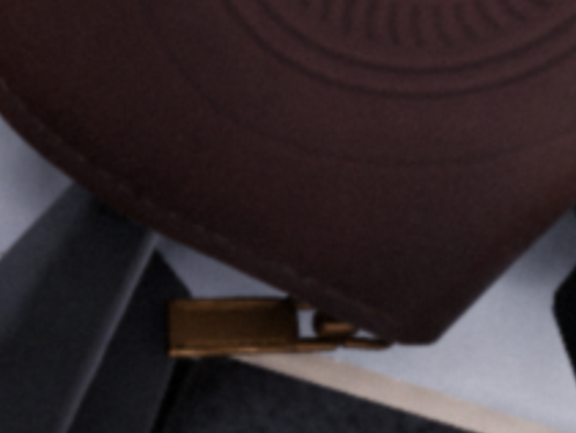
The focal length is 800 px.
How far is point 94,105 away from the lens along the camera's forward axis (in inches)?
3.48

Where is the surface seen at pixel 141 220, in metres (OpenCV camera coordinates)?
(-0.016, 0.000, 0.094)

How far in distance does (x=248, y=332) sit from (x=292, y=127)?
3.0cm

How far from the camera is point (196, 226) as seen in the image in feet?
0.306

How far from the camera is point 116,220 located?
96 mm

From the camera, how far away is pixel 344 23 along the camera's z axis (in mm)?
79

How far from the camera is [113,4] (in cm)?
8.3

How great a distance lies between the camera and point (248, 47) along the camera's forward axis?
0.082 metres

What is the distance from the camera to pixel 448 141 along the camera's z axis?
0.083 meters

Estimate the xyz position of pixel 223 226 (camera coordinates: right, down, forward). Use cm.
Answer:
(-0.7, 0.1, 9.3)

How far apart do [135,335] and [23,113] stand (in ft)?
0.095

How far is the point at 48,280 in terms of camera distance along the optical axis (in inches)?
3.37

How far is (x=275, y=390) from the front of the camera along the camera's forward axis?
0.380 metres

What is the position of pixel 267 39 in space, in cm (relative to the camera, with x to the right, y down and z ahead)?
(-0.2, -1.8, 8.1)
